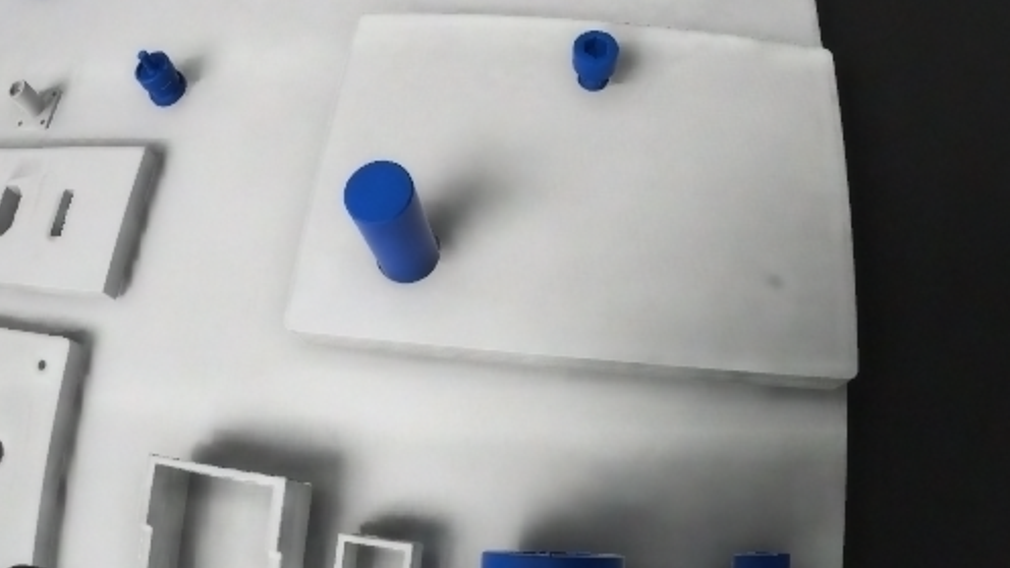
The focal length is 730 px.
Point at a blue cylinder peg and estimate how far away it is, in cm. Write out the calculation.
Location: (381, 220)
Endpoints: (362, 237), (422, 207)
Apparent span = √((422 − 362)² + (237 − 207)²) = 67 px
Real span ≈ 1.5 cm
Distance from the camera = focal length × real span ÷ apparent span = 730 × 1.5 ÷ 67 = 16.3 cm
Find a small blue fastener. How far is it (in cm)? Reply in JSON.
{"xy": [587, 53], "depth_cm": 18.9}
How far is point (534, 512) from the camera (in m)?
0.180
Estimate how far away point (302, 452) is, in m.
0.186
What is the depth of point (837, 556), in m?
0.173
